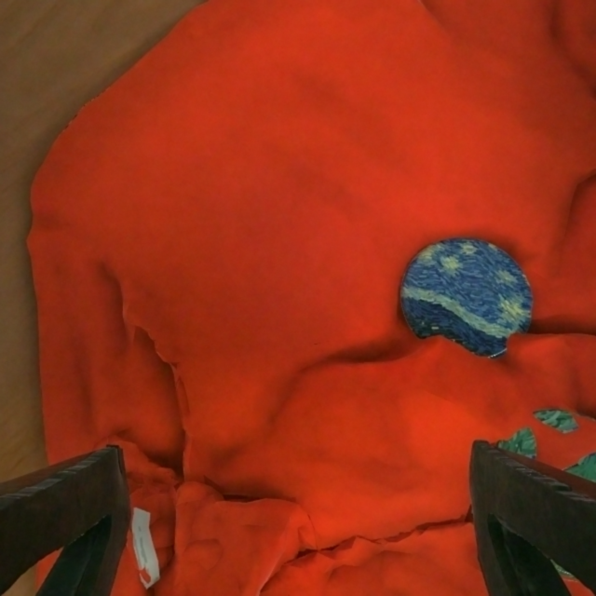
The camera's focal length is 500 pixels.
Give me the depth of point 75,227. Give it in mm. By my estimate, point 75,227 is 156 mm from the camera.
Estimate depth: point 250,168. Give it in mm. The depth of point 250,168 is 155 mm.
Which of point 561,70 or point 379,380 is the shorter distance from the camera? Comparing point 561,70 with point 379,380, the nearer to the camera is point 379,380.
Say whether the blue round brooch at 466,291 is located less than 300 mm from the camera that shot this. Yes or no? yes
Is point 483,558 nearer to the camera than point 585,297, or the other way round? In the comparison between point 585,297 and point 483,558, the closer to the camera is point 483,558.
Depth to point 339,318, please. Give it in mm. Measured from the camera, point 339,318 is 158 mm away.
